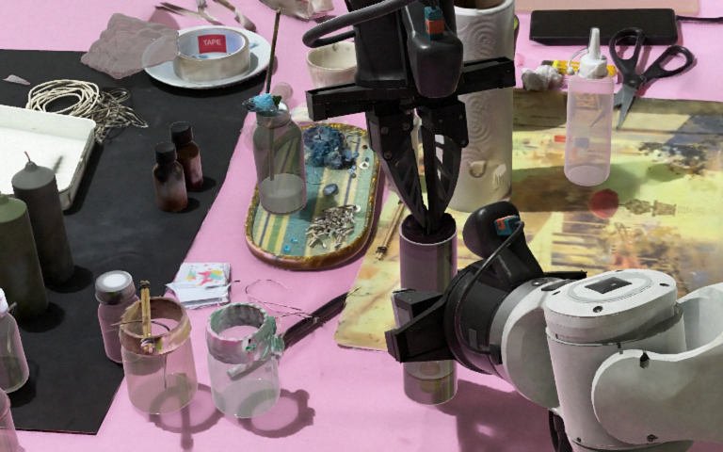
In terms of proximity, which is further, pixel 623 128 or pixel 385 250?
pixel 623 128

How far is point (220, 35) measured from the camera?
1541 millimetres

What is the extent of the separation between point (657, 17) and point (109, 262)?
0.717 meters

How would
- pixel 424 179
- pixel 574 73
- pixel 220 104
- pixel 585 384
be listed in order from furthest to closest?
1. pixel 220 104
2. pixel 424 179
3. pixel 574 73
4. pixel 585 384

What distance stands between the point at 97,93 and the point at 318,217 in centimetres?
35.1

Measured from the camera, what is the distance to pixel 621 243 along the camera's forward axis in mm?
1214

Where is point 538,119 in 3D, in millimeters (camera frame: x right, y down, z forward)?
(183, -110, 1406)

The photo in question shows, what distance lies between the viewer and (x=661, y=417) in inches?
28.37

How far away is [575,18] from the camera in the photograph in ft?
5.173

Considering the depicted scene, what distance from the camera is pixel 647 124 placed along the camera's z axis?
4.547 feet

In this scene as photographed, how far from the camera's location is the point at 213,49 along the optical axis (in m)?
1.551

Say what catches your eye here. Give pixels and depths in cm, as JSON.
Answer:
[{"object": "green trimmed glass jar", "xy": [238, 376], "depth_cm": 101.5}, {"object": "black scissors", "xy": [625, 87], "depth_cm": 144.0}, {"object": "brown bottle", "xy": [170, 190], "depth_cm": 127.3}, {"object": "translucent rippled sheet", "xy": [151, 40], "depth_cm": 150.9}, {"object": "clear squeeze bottle", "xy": [596, 98], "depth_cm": 123.9}]

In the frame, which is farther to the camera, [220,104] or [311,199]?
[220,104]

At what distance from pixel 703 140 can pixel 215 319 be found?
0.576 metres

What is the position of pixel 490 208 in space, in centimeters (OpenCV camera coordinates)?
(8.2, -1.1, 86.5)

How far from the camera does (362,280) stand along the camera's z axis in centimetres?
118.0

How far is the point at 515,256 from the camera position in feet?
2.821

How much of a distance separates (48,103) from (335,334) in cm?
53.3
